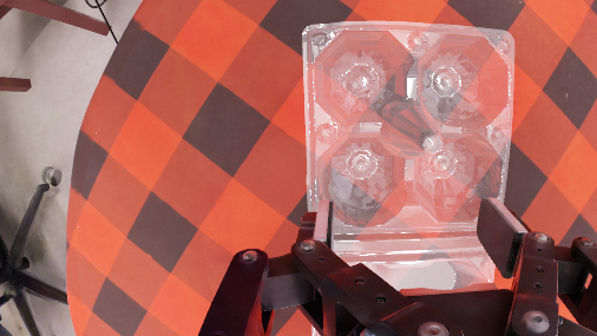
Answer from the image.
How far across, left or right, is point (515, 136) from the jaws?
Answer:
From here, 78 millimetres right.
What's the straight-line gap from fingertip to point (124, 296)?
Answer:
It's 207 millimetres.
What's the image-vertical offset of point (515, 136) from the gripper's line in the wrist camera?
Answer:
You need 29 millimetres up.
Determine the axial distance between the fingertips and point (515, 136).
Answer:
Roughly 45 millimetres.
